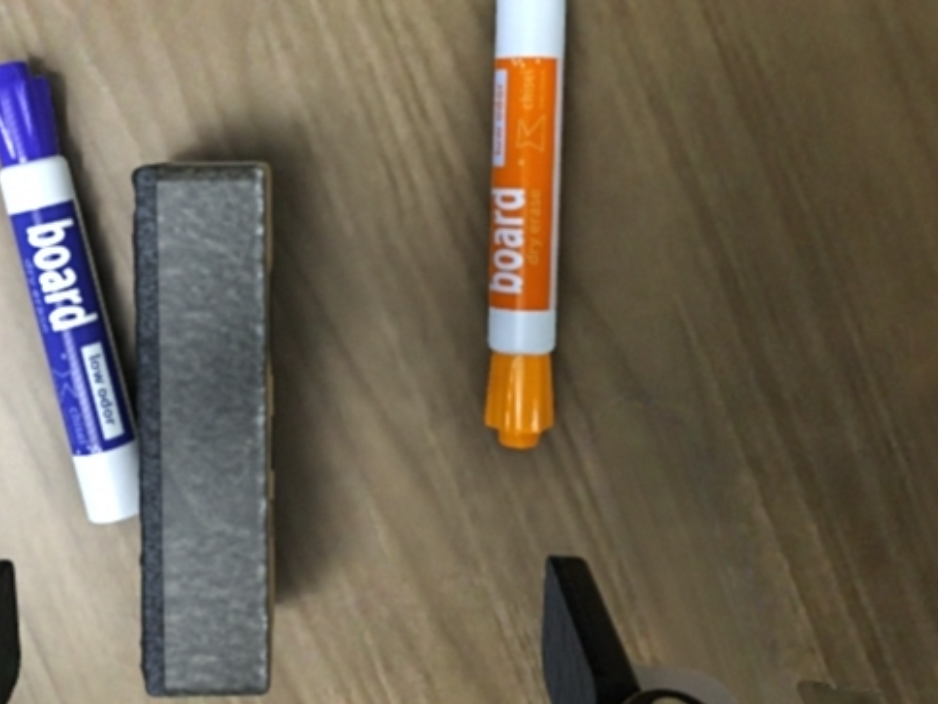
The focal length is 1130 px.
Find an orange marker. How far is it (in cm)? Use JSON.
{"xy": [525, 207], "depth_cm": 28.8}
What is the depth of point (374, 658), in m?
0.316
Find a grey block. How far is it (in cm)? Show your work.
Position in the image: (190, 383)
Edges: (200, 162), (210, 695)
Apparent span = sqrt((210 - 200)^2 + (695 - 162)^2) = 533 px
Real span: about 12.4 cm
Distance = focal length * real span / apparent span = 1130 * 12.4 / 533 = 26.3 cm
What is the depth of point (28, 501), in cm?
30.8
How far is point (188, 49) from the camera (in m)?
0.298
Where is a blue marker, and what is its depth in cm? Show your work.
Position in the image: (99, 463)
Edges: (30, 160), (123, 518)
Apparent span = sqrt((123 - 30)^2 + (518 - 160)^2) = 370 px
Real span: about 9.5 cm
Distance = focal length * real span / apparent span = 1130 * 9.5 / 370 = 29.0 cm
